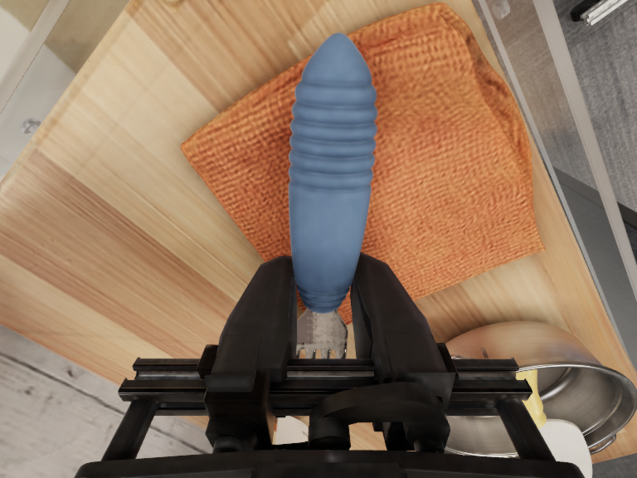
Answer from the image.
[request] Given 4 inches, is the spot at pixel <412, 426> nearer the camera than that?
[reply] yes
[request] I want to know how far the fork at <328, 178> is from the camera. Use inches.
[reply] 3.1 inches
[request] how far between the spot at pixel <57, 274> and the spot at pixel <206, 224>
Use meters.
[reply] 0.078 meters
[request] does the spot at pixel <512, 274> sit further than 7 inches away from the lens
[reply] no
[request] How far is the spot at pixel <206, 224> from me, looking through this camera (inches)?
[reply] 5.0 inches
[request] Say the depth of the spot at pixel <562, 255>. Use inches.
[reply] 5.2 inches
